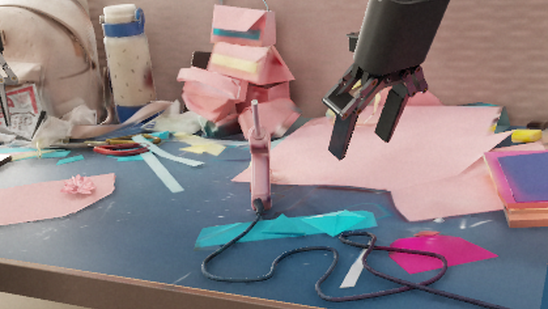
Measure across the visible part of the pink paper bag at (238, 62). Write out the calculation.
Real size ~ 13.9 cm
Opposite edges: (208, 61), (286, 65)
Size in pixels = sqrt((286 - 208)**2 + (65 - 61)**2) = 78 px
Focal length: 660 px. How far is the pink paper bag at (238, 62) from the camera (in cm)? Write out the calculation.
Distance from the camera = focal length * real size / size in pixels = 660 * 13.9 / 78 = 117.6 cm
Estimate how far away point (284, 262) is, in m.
0.686
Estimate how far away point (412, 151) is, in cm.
96.1
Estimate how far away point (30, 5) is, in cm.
119.0
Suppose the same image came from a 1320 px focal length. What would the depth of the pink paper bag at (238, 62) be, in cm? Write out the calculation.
Distance from the camera = focal length * real size / size in pixels = 1320 * 13.9 / 78 = 235.2 cm
